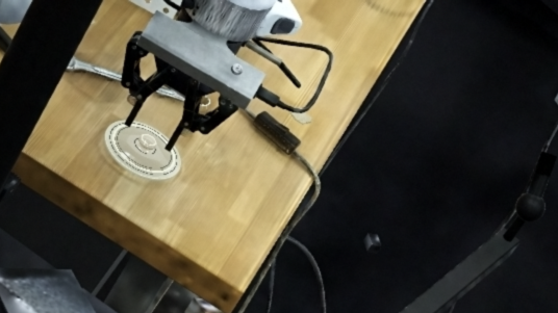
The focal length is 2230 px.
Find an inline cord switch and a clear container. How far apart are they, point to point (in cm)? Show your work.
Inline cord switch: at (282, 140), depth ≈ 261.4 cm
Clear container: at (133, 146), depth ≈ 247.1 cm
Offset in the image plane ≈ 16.5 cm
Depth offset = 261.4 - 247.1 = 14.3 cm
Distance = sqrt(offset in the image plane^2 + depth offset^2) = sqrt(16.5^2 + 14.3^2) = 21.8 cm
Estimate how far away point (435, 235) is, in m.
4.00
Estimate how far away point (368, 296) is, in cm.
377.1
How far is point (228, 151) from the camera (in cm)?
257.1
